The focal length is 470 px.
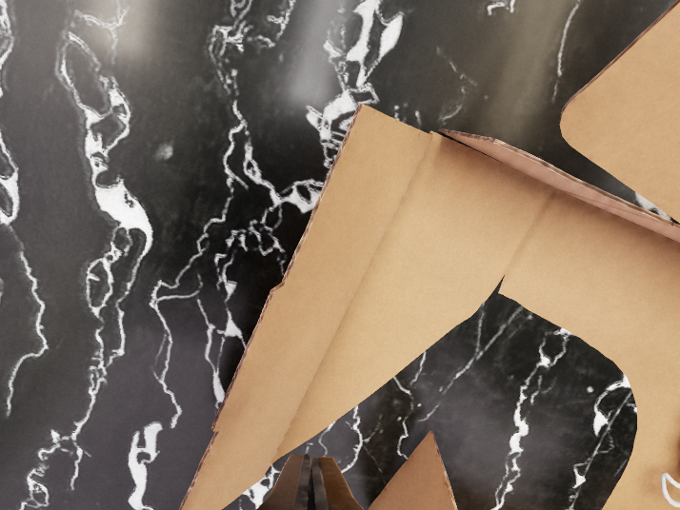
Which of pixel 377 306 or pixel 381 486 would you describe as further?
pixel 381 486

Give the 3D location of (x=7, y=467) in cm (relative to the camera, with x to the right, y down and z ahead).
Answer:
(-16.1, 10.3, 22.3)

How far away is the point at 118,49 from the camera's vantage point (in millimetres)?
170

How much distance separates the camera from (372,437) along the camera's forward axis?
234mm

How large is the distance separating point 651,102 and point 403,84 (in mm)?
92

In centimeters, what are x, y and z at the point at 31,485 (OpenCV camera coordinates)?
(-15.1, 11.3, 22.7)

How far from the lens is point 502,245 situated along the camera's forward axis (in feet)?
0.679

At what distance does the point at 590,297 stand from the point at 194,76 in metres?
0.195

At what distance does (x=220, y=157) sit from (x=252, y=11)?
0.057 meters

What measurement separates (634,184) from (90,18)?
0.190 metres

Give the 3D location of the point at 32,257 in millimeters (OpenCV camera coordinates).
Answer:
(-131, 1, 192)

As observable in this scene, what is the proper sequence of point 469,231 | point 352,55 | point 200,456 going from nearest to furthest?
point 352,55
point 469,231
point 200,456

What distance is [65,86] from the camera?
0.172 metres

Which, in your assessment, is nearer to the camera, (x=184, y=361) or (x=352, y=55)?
(x=352, y=55)

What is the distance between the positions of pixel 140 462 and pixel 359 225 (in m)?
0.164

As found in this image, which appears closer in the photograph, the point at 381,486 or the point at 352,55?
the point at 352,55

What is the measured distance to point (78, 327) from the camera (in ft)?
0.667

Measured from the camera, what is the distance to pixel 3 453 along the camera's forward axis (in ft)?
0.722

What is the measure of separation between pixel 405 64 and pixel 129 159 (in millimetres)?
117

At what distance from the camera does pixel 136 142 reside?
0.593 ft

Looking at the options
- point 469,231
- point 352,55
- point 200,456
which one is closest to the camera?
point 352,55

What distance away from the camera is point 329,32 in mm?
175

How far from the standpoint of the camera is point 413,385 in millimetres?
227
